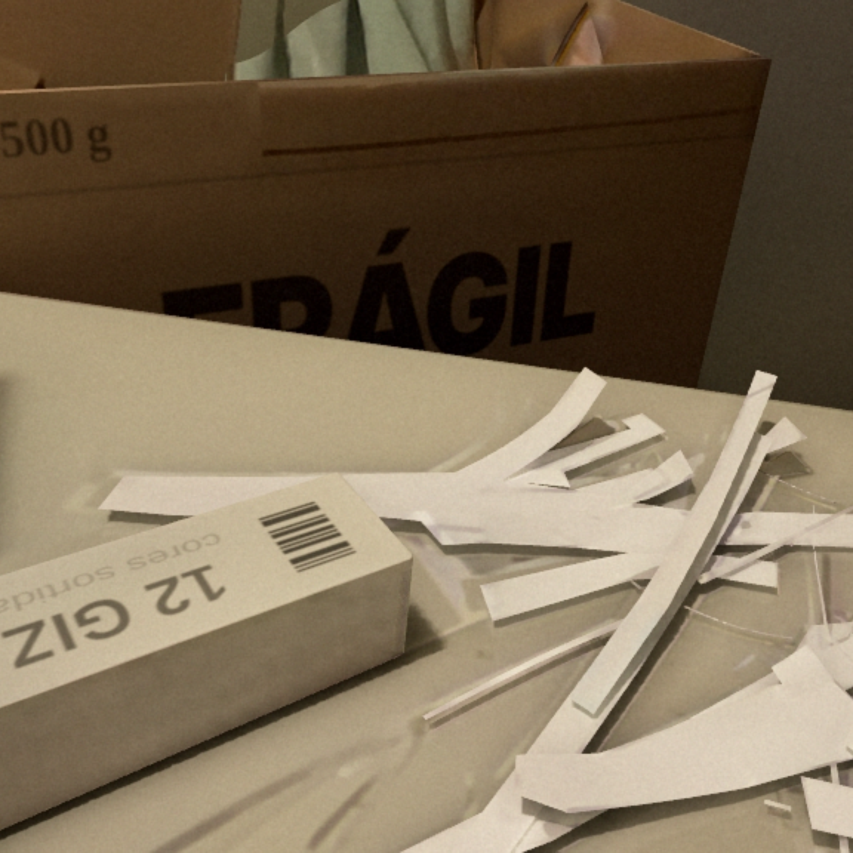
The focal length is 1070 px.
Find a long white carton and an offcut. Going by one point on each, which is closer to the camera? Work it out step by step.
Long white carton: at (128, 692), depth: about 25.9 cm
Offcut: at (601, 681), depth: about 30.4 cm
Depths: 25.9 < 30.4
Closer: long white carton
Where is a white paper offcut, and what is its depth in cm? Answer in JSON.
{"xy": [661, 760], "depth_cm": 28.5}
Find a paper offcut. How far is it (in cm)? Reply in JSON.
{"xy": [530, 591], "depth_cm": 34.5}
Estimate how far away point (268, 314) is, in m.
0.597
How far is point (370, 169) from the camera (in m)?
0.580
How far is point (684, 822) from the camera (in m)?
0.280
